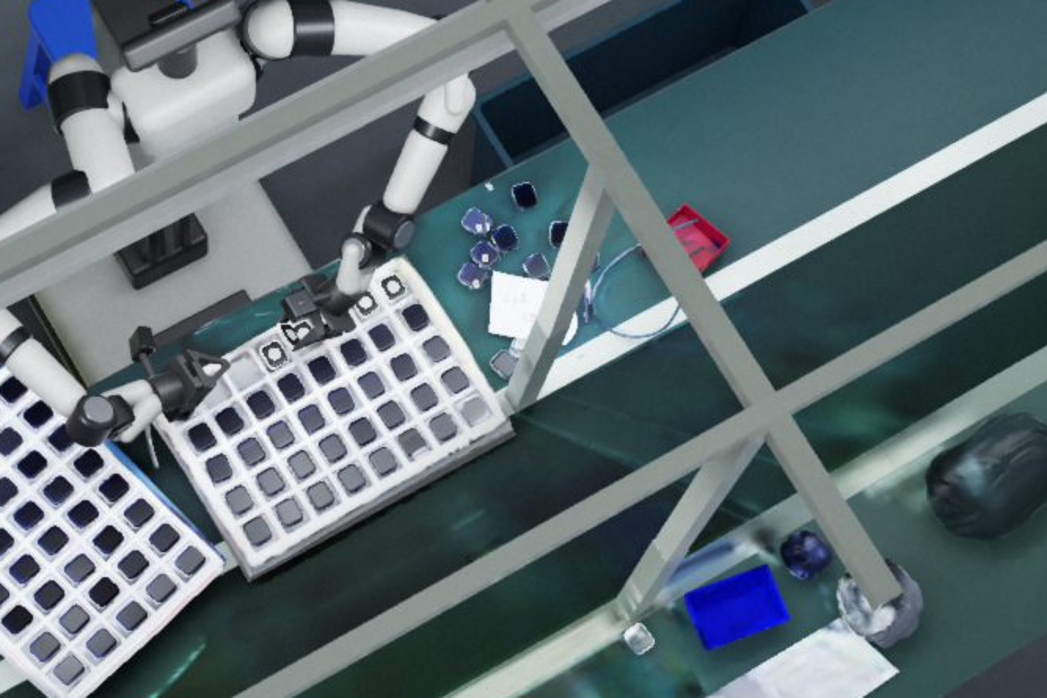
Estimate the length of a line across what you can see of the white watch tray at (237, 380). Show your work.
True size ~ 49.7 cm
Edge pixels: (196, 490), (461, 336)
Apparent size = sqrt((461 - 196)**2 + (490 - 336)**2) = 306 px
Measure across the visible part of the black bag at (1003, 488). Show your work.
True size ~ 16.9 cm
Edge pixels: (967, 436), (1026, 520)
Apparent size = sqrt((1026 - 967)**2 + (520 - 436)**2) = 103 px
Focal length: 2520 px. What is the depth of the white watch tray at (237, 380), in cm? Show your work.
Distance = focal length * true size / apparent size = 2520 * 49.7 / 306 = 409.3 cm
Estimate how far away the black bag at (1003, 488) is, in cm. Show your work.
Distance = focal length * true size / apparent size = 2520 * 16.9 / 103 = 413.5 cm
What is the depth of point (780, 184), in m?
4.295
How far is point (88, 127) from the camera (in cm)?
363.9
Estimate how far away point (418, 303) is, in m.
4.109
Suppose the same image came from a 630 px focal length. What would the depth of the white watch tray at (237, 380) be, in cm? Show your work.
Distance = focal length * true size / apparent size = 630 * 49.7 / 306 = 102.3 cm
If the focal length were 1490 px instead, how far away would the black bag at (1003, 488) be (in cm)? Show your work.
Distance = focal length * true size / apparent size = 1490 * 16.9 / 103 = 244.5 cm
